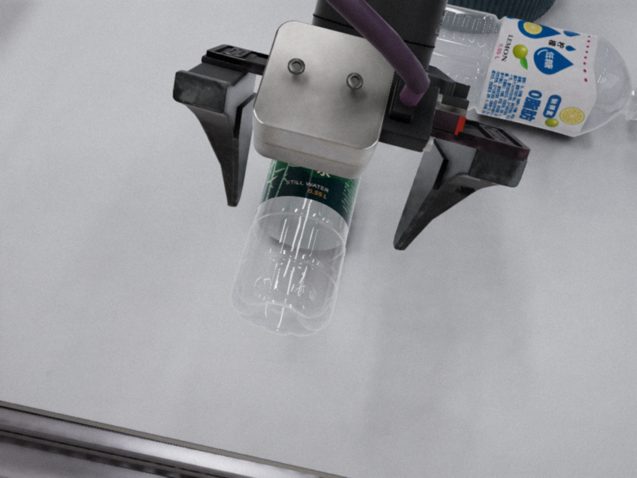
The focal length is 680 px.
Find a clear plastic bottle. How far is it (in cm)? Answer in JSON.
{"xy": [309, 224], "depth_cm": 41.3}
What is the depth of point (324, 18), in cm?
29.2
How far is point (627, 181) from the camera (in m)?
0.512
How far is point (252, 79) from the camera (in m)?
0.354
